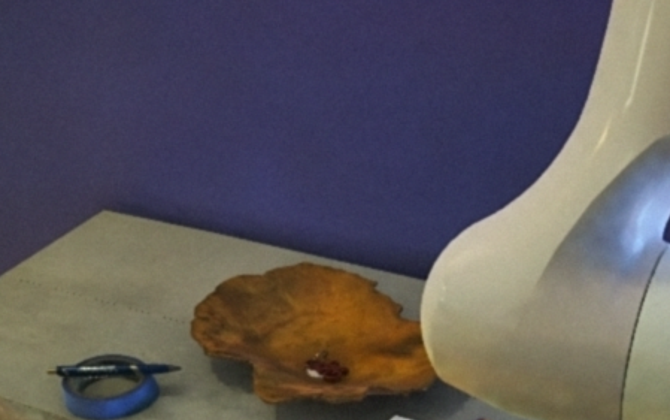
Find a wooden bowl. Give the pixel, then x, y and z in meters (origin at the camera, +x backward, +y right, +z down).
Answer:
(246,331), at (-1.449, -0.101, 0.140)

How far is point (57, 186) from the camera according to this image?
1.84 m

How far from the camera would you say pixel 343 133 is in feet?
5.21

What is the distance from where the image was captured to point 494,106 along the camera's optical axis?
1.48 meters

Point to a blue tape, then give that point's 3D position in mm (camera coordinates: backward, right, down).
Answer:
(81,404), at (-1337, -269, 206)

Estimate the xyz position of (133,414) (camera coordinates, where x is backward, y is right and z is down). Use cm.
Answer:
(-134.9, -21.6, 22.0)

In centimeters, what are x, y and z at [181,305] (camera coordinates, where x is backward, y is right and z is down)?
(-156.3, -19.0, 11.9)

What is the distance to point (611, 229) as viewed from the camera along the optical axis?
2.063ft

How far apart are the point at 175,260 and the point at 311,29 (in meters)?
0.36

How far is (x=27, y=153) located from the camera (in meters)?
1.84

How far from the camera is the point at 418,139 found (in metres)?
1.54

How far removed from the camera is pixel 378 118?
155.7 cm

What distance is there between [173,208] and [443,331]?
44.48 inches

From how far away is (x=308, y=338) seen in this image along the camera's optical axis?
146.5 centimetres

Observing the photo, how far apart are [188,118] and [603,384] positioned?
1129 mm

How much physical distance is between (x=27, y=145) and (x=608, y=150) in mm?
1336
